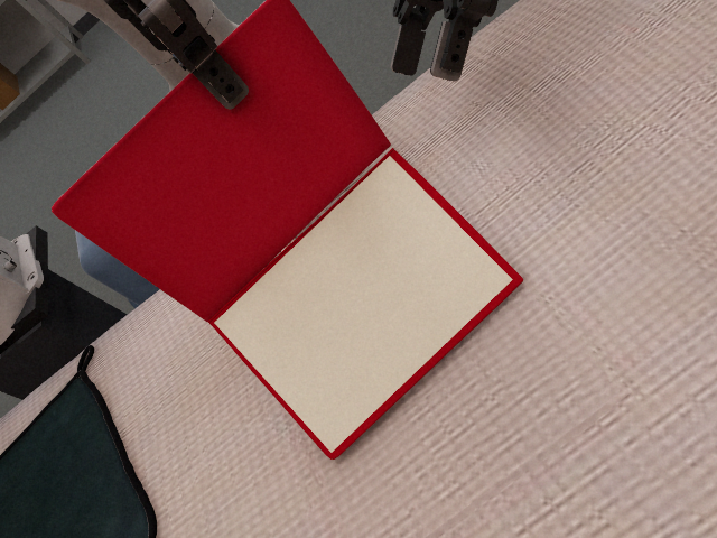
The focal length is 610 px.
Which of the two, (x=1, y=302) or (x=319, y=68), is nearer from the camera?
(x=319, y=68)

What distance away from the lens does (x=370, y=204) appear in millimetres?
519

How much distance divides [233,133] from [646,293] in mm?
329

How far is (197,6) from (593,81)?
0.451 metres

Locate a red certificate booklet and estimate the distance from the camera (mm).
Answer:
[348, 322], 511 mm

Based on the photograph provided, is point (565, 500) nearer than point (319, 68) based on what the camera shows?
Yes

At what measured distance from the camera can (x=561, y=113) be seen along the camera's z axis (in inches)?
22.88

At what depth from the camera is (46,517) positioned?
65.6 cm

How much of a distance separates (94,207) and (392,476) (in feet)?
0.993

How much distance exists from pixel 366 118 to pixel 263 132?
0.291ft

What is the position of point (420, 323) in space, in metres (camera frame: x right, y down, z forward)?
(0.052, 0.045, 0.507)

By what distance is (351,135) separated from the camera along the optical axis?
0.498m

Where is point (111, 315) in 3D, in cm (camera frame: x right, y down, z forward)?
(-43.0, 8.1, 105.7)

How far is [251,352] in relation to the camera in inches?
20.30

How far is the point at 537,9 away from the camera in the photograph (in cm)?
67.5

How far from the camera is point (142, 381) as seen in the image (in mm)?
697

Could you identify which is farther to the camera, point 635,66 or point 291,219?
point 635,66

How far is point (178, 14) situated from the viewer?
343 mm
